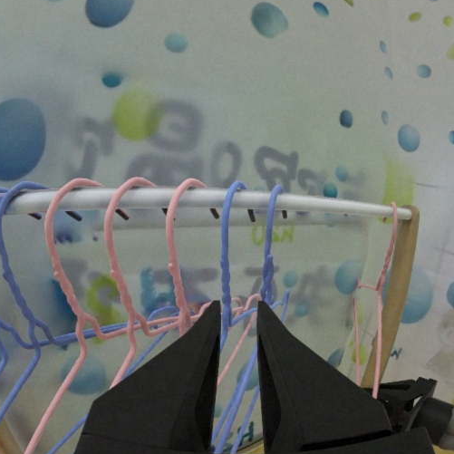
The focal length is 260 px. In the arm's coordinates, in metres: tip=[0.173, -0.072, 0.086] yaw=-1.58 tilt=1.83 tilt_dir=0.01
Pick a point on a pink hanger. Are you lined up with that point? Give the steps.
Pink hanger: pixel (68, 186)
Where the gripper would land if lowered vertically: (229, 418)
Gap right in the picture ≈ -0.089 m
Gap up in the picture ≈ 0.009 m
Picture right, in the arm's axes = (cos(yaw), sin(yaw)) = (cos(-1.58), sin(-1.58)) = (-0.009, -1.000)
Picture up, in the arm's axes = (-sin(yaw), cos(yaw)) = (1.000, -0.009)
Move = gap right · picture right + gap up · picture up = -0.089 · (-0.009, -1.000) + 0.009 · (1.000, -0.009) = (0.010, 0.089) m
Goal = tip + move = (0.173, -0.072) + (0.010, 0.089) = (0.183, 0.017) m
Length of the move = √(0.010² + 0.089²) = 0.090 m
Lined up (within 0.02 m)? 0.090 ≥ 0.02, so no
